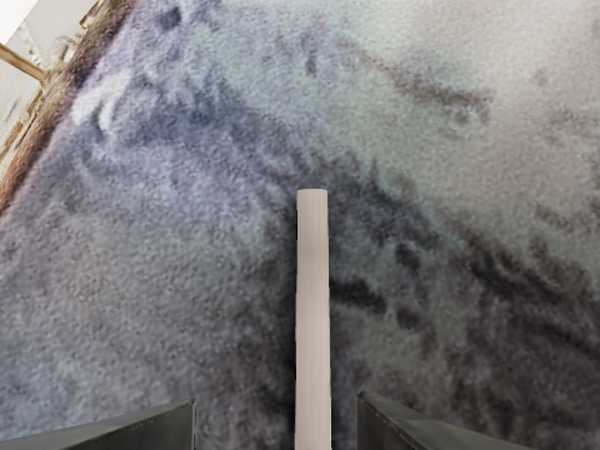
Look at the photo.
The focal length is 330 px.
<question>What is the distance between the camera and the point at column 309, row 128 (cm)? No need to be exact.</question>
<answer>14 cm</answer>
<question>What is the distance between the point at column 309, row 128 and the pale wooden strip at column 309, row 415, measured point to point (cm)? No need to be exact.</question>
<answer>11 cm</answer>
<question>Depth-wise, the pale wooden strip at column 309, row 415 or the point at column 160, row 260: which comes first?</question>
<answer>the pale wooden strip at column 309, row 415</answer>
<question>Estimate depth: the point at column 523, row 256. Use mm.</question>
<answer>122 mm</answer>
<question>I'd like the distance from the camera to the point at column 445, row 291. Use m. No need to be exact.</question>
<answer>0.12 m</answer>
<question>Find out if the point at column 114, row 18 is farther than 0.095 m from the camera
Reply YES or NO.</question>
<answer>YES</answer>
